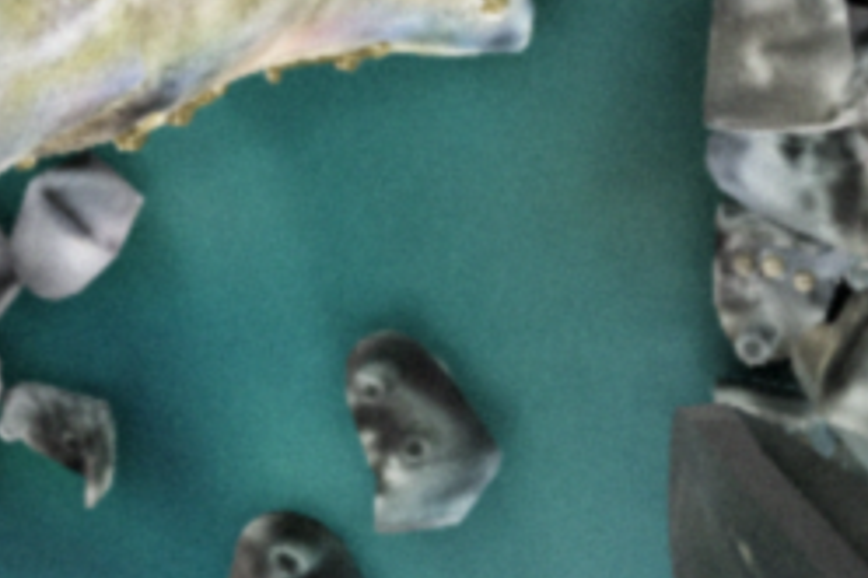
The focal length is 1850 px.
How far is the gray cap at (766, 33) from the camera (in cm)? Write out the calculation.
True size ≈ 1.6 cm
Endpoints: (710, 33), (849, 33)
Size in pixels = 849 − 710 = 139 px
Depth = focal length × true size / size in pixels = 1850 × 1.6 / 139 = 21.3 cm
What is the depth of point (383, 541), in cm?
32.4
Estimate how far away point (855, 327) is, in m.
0.243
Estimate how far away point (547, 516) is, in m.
0.304
